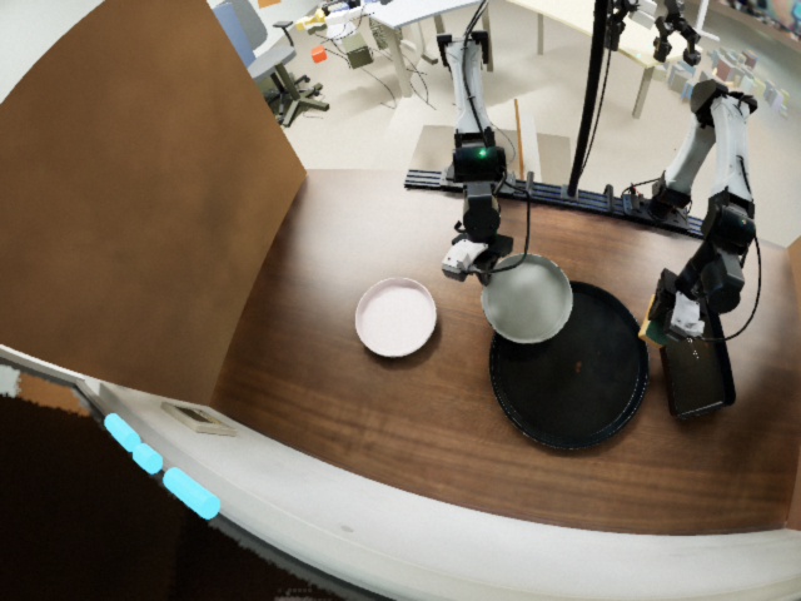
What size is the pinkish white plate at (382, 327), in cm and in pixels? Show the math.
Real size ~ 18.3 cm
Edges: (355, 316), (435, 316)
Size in the image = 435 - 355 = 80 px
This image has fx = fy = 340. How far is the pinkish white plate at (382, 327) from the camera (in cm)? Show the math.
Distance = focal length * real size / size in the image = 340 * 18.3 / 80 = 77.8 cm
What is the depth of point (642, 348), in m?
0.611
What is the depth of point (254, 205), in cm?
86.3
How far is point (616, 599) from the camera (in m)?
0.214
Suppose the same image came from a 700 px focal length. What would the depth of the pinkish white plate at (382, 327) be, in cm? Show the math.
Distance = focal length * real size / size in the image = 700 * 18.3 / 80 = 160.1 cm
